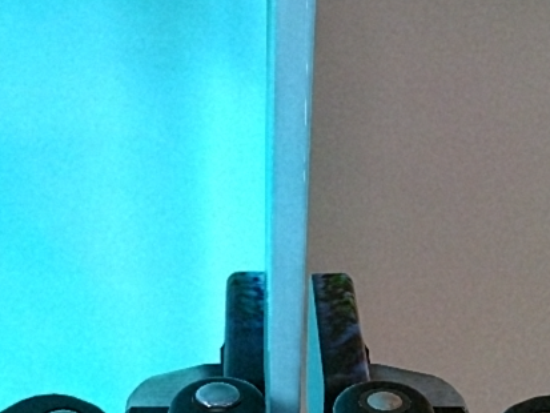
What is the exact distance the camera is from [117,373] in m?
0.29

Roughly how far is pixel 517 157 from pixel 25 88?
12.3 cm

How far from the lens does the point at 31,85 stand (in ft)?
0.79

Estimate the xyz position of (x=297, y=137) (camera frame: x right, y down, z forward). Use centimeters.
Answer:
(0.2, -0.7, 12.2)

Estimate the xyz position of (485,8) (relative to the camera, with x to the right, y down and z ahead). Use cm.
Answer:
(4.8, -4.5, 27.2)

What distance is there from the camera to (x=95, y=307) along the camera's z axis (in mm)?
276

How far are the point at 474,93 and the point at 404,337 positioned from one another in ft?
0.27

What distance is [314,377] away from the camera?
173 millimetres

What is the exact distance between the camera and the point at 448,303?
1.074 ft

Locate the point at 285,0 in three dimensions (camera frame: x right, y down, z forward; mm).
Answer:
(1, -19, 112)

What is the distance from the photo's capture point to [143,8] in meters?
0.23

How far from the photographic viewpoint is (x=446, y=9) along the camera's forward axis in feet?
0.90

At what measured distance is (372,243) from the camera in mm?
318

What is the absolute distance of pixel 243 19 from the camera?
0.23m
